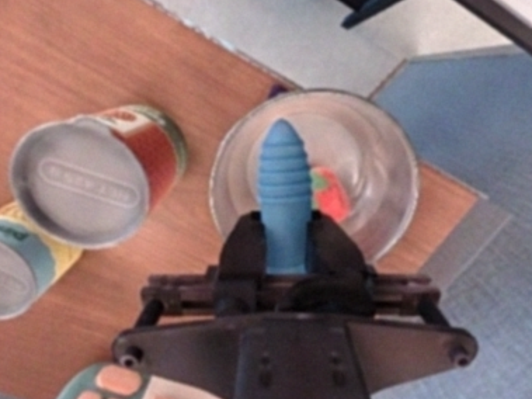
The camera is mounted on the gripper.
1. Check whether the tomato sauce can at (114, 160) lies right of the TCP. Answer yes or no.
no
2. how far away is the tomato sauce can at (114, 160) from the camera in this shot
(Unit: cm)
14.8
